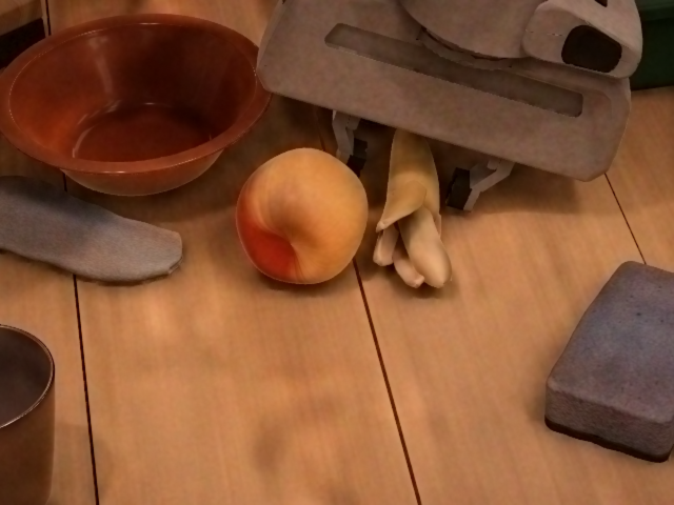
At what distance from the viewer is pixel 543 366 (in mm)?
1023

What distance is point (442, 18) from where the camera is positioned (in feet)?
3.307

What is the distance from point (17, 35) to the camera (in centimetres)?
125.5

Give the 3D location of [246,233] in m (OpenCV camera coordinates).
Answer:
(-0.048, -0.010, 1.053)

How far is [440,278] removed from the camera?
1054mm

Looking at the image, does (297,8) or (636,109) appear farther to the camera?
(636,109)

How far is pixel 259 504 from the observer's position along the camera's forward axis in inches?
37.59

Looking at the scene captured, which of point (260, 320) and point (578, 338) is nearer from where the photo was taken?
point (578, 338)

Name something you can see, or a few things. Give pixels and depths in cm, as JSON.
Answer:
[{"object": "orange bowl", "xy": [117, 100], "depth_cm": 121.2}, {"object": "banana", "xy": [415, 195], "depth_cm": 108.5}]

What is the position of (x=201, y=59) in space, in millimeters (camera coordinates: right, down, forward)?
(-82, -117, 1200)

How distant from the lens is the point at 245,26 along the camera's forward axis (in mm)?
1289

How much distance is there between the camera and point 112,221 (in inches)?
43.78

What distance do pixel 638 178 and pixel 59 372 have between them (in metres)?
0.353

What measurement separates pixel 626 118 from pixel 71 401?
32.8 cm

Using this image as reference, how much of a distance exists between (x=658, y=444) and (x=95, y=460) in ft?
0.905

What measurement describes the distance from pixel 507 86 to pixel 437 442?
0.201 meters

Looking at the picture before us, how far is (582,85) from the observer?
104.2 cm

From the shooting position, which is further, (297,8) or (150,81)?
(150,81)
